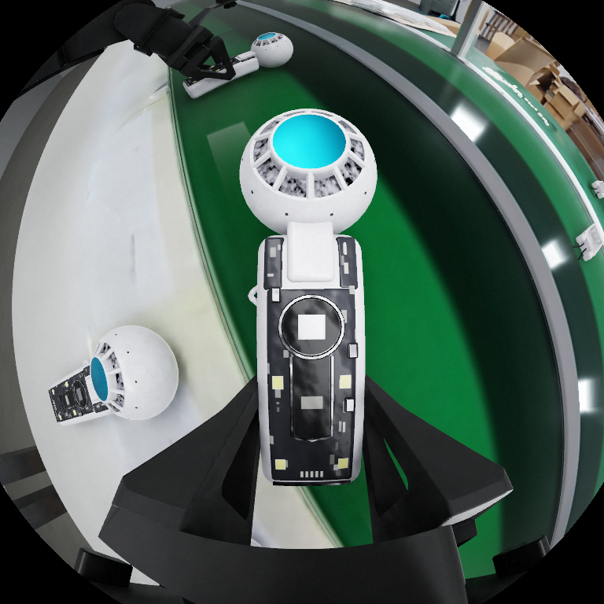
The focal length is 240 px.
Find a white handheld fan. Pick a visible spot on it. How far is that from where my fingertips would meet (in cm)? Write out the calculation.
Where the fingertips would meet: at (310, 384), depth: about 10.7 cm
White handheld fan: at (313, 194), depth: about 8.3 cm
Forward = object depth - fingertip depth = 8.3 - 10.7 = -2.4 cm
Right of the fingertips: about 0.0 cm
Down from the fingertips: about -7.7 cm
Total distance = sqrt(forward^2 + right^2 + down^2) = sqrt((-2.4)^2 + 0.0^2 + (-7.7)^2) = 8.1 cm
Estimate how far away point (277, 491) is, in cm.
14.8
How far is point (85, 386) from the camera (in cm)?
13.0
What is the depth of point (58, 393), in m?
0.132
